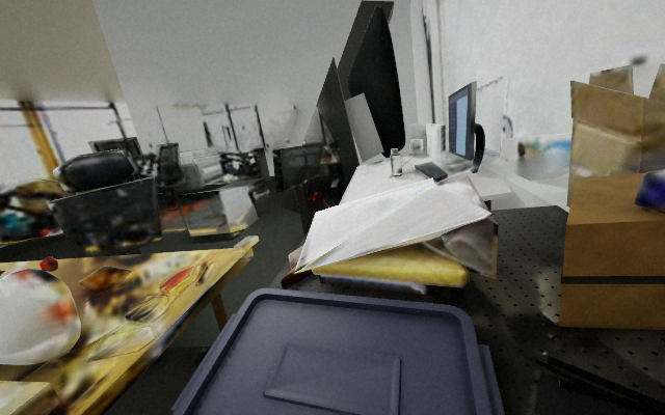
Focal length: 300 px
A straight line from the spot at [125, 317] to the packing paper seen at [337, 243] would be 62 cm long.
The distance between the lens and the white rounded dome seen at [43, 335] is 59 cm.
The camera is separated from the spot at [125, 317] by 76 cm.
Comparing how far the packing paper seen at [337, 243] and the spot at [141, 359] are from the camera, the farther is the spot at [141, 359].
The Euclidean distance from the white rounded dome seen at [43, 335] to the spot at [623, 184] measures 110 cm.
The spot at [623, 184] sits 50 cm from the camera.
